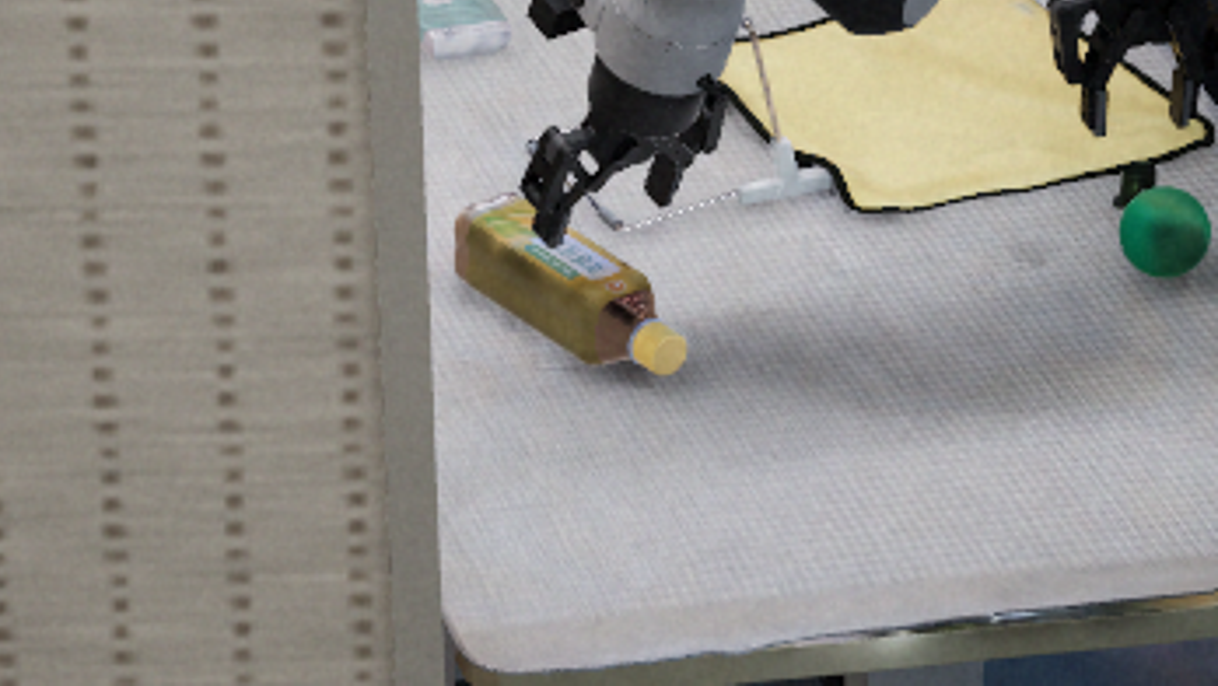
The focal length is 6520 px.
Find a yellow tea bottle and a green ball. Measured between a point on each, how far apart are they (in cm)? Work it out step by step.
Yellow tea bottle: pixel (572, 299), depth ≈ 428.1 cm
Green ball: pixel (1177, 222), depth ≈ 436.7 cm
Difference across the image ≈ 41.2 cm
Depth difference = 436.7 - 428.1 = 8.6 cm
Distance = √(difference across the image² + depth difference²) = √(41.2² + 8.6²) = 42.1 cm
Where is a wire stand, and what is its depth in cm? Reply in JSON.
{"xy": [785, 166], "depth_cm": 449.1}
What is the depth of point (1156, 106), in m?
4.62
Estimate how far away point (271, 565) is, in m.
3.70
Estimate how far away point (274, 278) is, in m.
3.61
